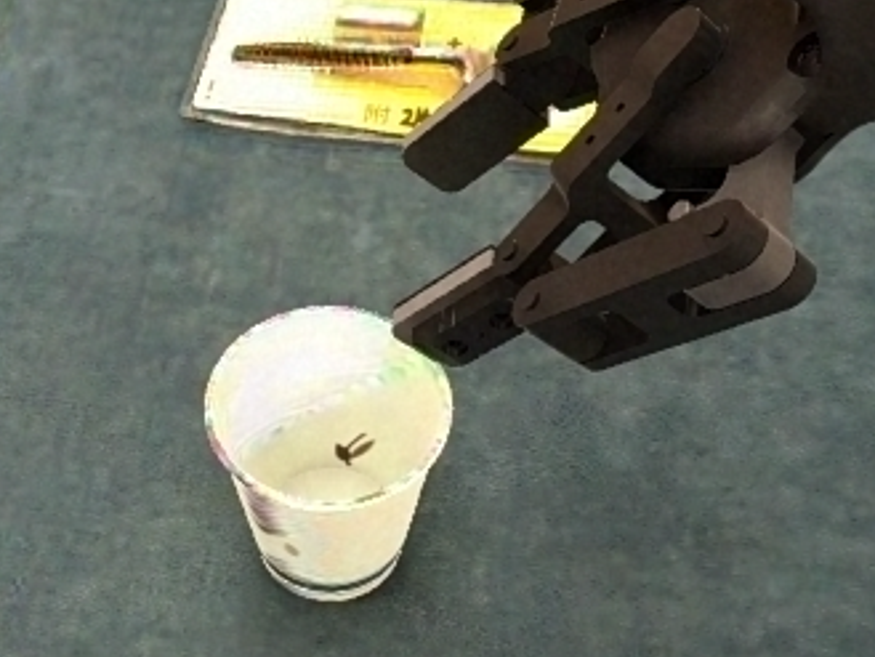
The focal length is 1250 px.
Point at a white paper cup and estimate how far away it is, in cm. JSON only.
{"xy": [320, 445], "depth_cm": 46.6}
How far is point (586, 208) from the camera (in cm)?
27.8
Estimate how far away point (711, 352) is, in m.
0.507
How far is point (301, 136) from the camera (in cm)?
57.9
